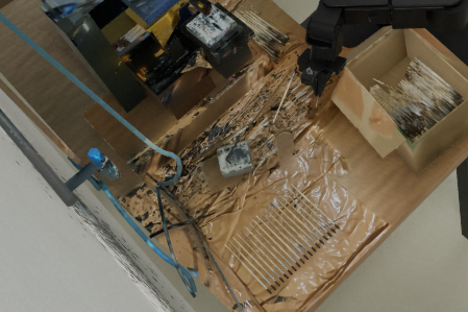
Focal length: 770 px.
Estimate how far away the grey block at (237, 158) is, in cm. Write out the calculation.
Actual span ≈ 8.6 cm
Edges: (218, 163), (251, 155)
Apparent span = √((251 - 218)² + (163 - 155)²) = 34 px
Distance from the camera = focal length · actual span / apparent span = 770 · 8.6 / 34 = 194.8 cm
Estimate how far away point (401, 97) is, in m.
1.964
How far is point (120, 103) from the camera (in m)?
2.018
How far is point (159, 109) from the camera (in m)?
2.047
